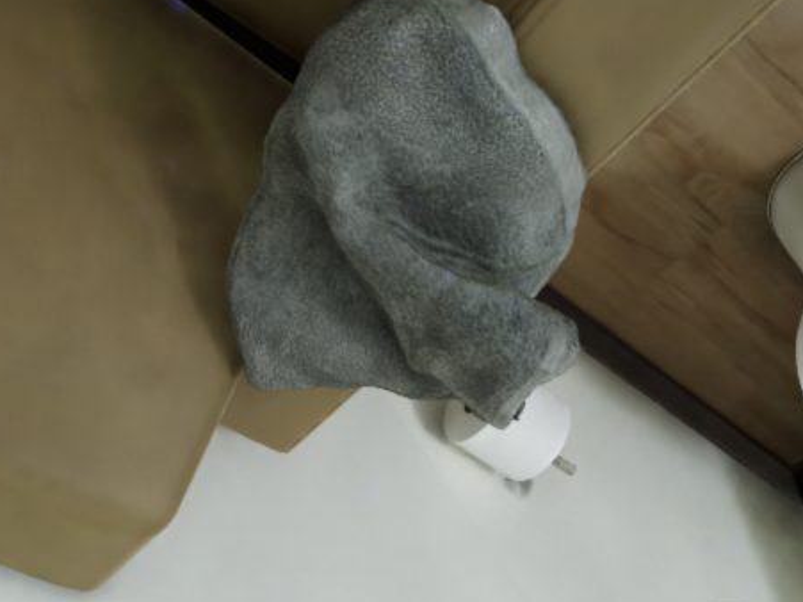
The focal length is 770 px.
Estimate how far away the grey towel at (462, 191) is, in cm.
47.6
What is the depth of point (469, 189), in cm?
44.3
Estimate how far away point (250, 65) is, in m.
0.689
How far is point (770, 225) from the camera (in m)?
1.299
